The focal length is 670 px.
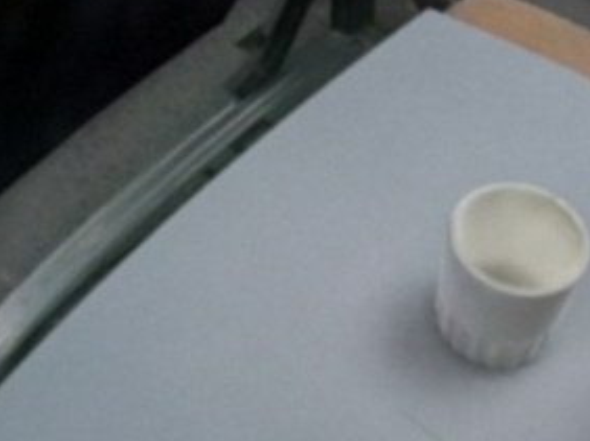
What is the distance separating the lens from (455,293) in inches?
11.25

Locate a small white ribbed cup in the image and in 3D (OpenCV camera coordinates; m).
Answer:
(517, 297), at (0.090, 0.031, 0.258)

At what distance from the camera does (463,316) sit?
0.947 ft

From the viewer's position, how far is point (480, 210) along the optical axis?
0.994 feet

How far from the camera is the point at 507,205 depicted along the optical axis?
30.4cm
